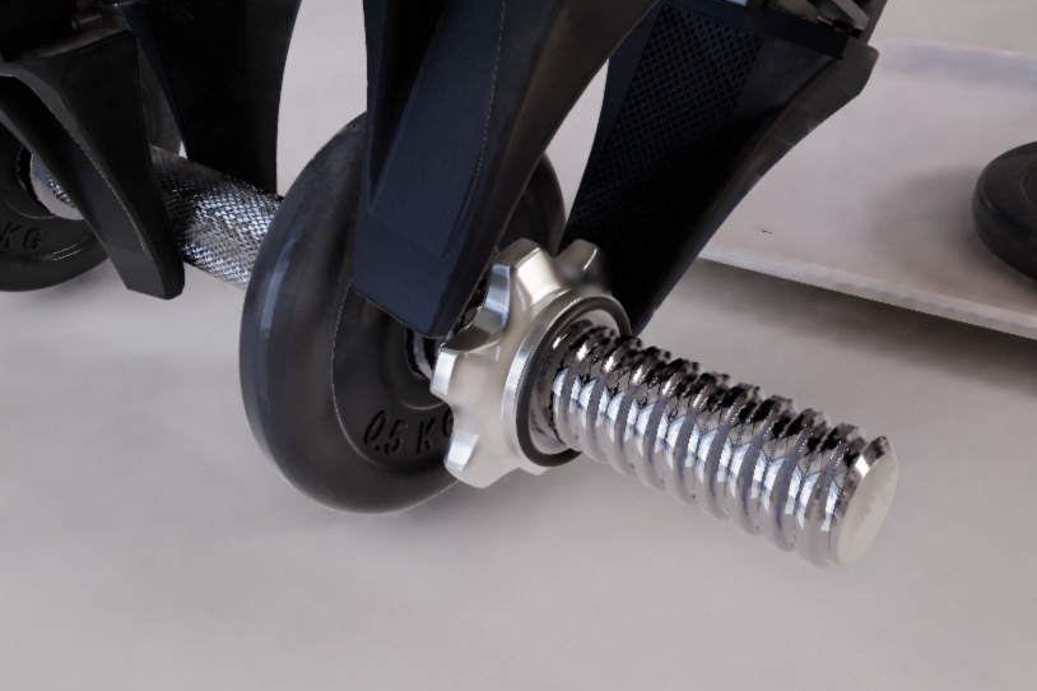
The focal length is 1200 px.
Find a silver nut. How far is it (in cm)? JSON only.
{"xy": [492, 375], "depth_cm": 22.3}
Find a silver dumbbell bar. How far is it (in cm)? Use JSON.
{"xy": [714, 417], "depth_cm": 20.4}
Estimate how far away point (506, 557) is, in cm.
26.2
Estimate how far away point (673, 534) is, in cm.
26.4
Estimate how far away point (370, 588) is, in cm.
25.7
